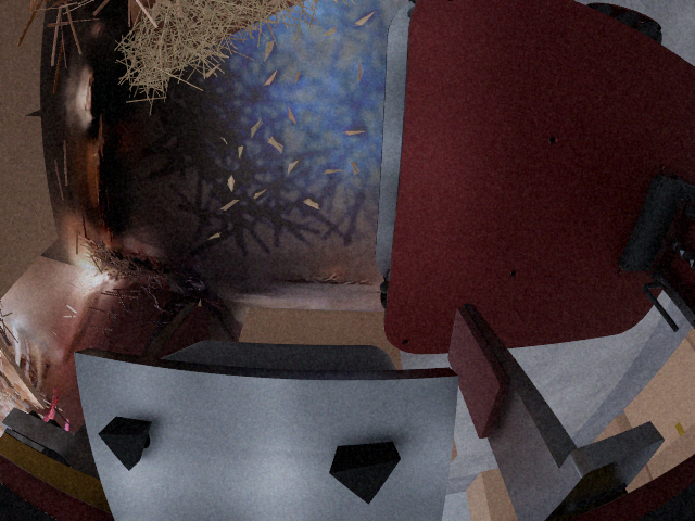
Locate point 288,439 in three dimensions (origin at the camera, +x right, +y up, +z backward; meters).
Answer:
(-0.004, -0.011, -0.018)

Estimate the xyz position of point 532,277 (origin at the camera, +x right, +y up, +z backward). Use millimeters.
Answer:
(272, -25, -431)

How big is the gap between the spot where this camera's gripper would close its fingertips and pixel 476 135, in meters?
0.295

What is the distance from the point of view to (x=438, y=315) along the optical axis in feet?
1.544

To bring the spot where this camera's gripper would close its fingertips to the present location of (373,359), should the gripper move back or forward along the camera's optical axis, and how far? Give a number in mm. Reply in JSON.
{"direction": "back", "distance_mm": 88}

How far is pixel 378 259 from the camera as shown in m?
0.633

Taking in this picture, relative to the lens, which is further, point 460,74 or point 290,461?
point 460,74

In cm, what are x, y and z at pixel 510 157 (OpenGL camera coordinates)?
(18.5, 11.6, -32.9)

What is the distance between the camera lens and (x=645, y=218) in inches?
13.83

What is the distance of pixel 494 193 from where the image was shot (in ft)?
1.169

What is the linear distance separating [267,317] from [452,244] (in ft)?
2.060

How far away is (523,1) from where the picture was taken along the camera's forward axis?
0.225m

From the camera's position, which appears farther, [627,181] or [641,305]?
[641,305]

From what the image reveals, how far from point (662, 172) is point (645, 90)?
139 mm

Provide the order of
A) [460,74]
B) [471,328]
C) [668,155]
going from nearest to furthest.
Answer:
1. [471,328]
2. [460,74]
3. [668,155]

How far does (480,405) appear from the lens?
0.277ft

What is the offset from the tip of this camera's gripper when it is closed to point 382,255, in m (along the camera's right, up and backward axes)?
(0.074, 0.037, -0.511)

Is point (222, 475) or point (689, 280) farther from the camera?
point (689, 280)

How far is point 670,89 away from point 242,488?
0.561 meters

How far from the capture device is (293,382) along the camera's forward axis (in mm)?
18

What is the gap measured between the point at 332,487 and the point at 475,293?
468 millimetres

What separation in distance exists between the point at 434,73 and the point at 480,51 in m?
0.055

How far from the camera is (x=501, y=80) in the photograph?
280mm

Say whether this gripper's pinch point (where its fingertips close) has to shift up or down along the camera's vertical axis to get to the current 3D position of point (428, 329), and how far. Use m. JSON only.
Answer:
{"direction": "down", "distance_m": 0.079}

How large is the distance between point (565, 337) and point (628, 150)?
0.362 m

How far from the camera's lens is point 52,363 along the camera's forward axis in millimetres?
563

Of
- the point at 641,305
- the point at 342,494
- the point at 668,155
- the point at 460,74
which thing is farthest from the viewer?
the point at 641,305
